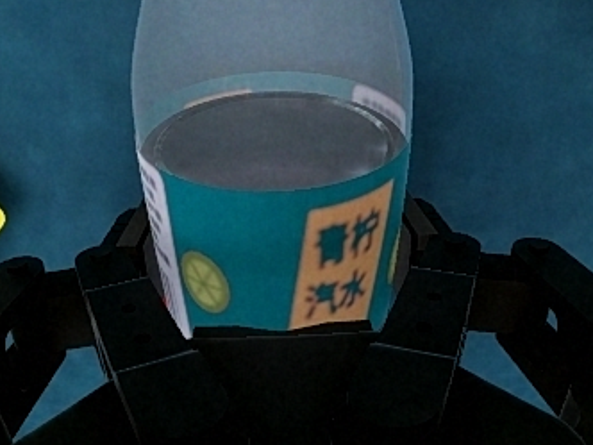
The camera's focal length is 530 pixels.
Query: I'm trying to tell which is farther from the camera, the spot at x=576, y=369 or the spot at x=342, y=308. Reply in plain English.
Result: Depth comparison of the spot at x=576, y=369 and the spot at x=342, y=308: the farther is the spot at x=342, y=308.
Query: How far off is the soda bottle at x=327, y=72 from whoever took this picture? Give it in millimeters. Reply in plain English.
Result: The scene depth at the soda bottle at x=327, y=72 is 83mm.
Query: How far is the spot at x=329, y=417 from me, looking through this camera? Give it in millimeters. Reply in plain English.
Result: The spot at x=329, y=417 appears at a camera distance of 71mm.
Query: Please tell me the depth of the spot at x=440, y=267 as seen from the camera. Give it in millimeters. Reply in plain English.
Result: The spot at x=440, y=267 appears at a camera distance of 105mm.
